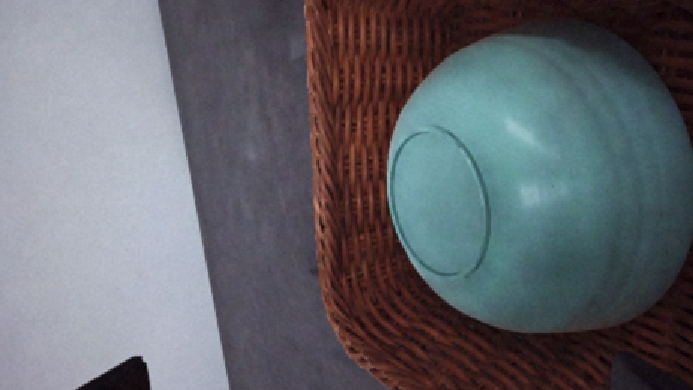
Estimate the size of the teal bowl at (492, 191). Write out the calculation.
Actual size ≈ 10.5 cm
Opposite edges: (492, 34), (591, 329)
Size in the image = √((591 - 492)² + (329 - 34)²) = 311 px
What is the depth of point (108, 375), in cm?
11.7
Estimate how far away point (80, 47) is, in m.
0.651
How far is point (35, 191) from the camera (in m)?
0.627
